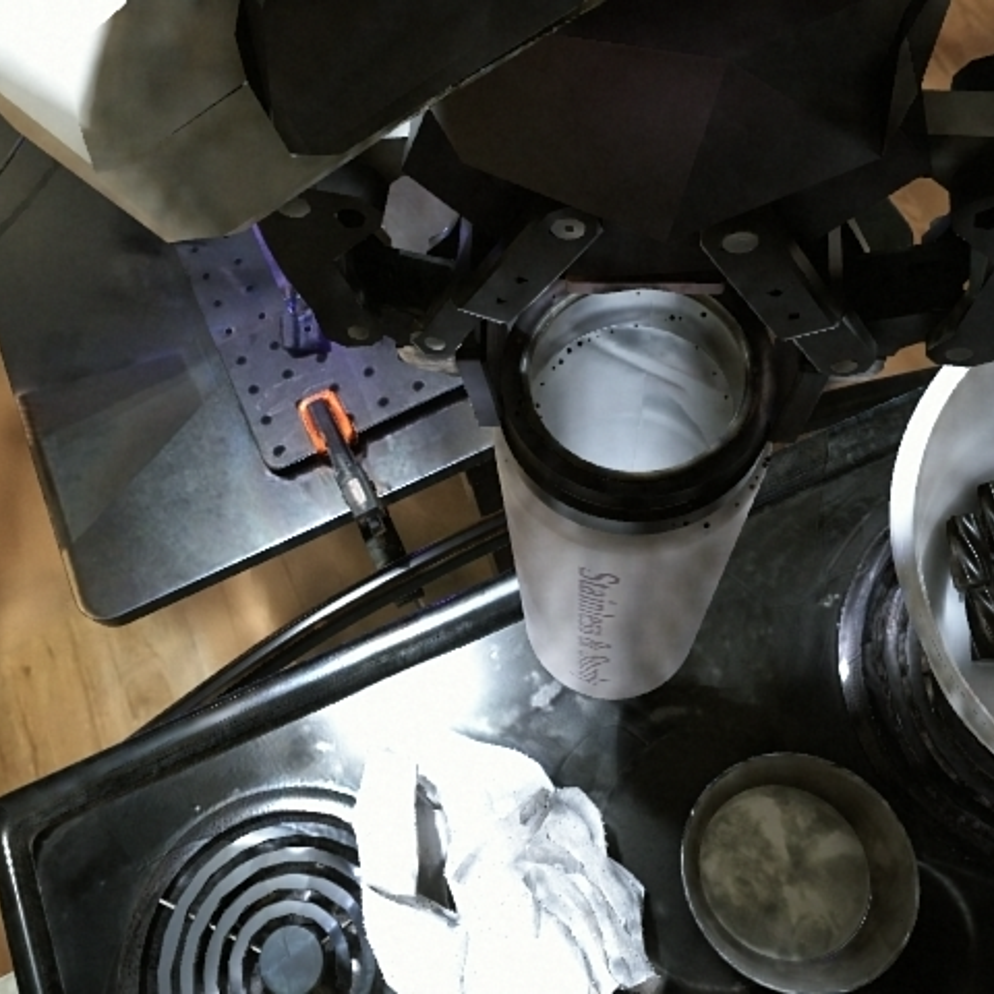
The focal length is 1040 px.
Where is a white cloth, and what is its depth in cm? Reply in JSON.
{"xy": [529, 914], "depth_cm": 46.7}
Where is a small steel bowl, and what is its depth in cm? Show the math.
Pixel: (790, 843)
Edge pixels: (681, 872), (919, 872)
Span in pixels = 919 - 681 = 238 px
True span ≈ 11.3 cm
Distance = focal length * true span / span in pixels = 1040 * 11.3 / 238 = 49.4 cm
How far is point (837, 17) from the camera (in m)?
0.114
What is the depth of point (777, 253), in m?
0.171
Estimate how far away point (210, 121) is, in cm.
6.5
